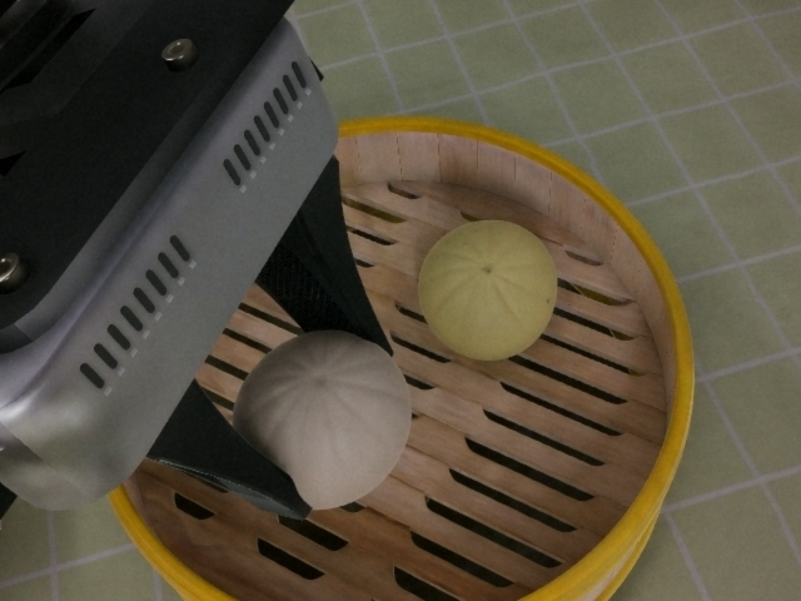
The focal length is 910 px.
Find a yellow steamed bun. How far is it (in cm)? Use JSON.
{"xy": [464, 273], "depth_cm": 34.0}
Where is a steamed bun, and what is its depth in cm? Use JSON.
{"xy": [307, 427], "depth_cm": 24.2}
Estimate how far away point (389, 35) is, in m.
0.508
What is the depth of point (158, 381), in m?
0.134
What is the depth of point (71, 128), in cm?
14.2
